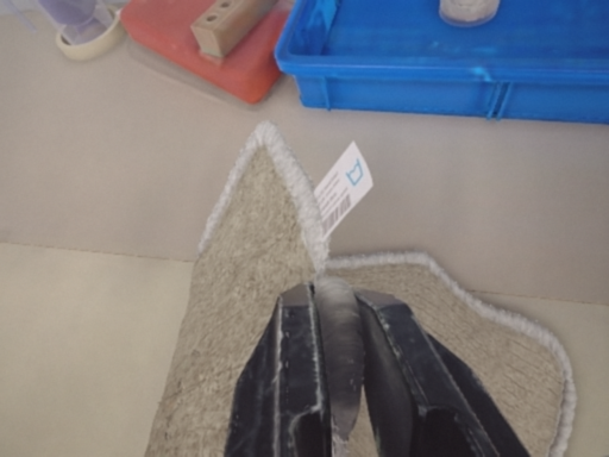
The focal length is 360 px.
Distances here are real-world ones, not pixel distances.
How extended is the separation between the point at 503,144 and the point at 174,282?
306 millimetres

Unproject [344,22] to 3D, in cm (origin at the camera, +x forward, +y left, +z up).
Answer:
(42.3, -4.7, 24.3)

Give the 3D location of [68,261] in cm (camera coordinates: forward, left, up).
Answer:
(33.9, 22.3, -3.1)

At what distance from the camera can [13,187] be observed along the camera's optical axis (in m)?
0.401

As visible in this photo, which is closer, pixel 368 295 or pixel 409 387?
pixel 409 387

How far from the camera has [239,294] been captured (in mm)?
135

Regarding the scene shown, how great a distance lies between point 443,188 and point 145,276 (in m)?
0.266

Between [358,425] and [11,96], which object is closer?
[358,425]

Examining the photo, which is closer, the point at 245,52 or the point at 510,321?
the point at 510,321

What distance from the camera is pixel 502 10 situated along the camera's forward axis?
382 mm

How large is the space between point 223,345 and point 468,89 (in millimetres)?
291

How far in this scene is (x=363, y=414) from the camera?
22.2cm

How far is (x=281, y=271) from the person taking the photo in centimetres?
12.5

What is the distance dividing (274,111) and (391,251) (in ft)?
0.655

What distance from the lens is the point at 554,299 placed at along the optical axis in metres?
0.244

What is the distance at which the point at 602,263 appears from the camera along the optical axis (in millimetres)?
249

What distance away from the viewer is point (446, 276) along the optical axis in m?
0.258

